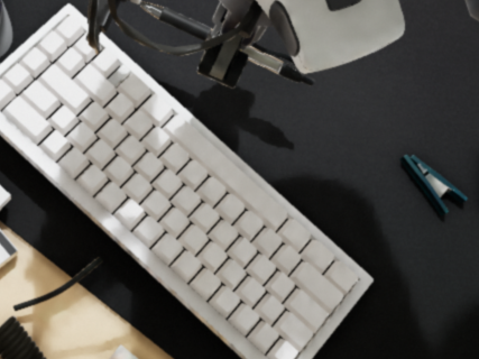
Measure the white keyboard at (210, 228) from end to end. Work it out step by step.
Real span ≈ 32.0 cm
Opposite edges: (16, 49), (328, 337)
Span in the image = √((328 - 16)² + (337 - 49)²) = 425 px
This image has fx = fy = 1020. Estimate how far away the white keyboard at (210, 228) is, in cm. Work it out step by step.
Depth = focal length · real span / span in the image = 1020 · 32.0 / 425 = 76.8 cm
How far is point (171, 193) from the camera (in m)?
0.768
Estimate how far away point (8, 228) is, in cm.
78.1
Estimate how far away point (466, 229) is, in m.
0.823
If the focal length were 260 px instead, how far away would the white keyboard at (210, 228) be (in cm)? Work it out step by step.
Depth = focal length · real span / span in the image = 260 · 32.0 / 425 = 19.6 cm
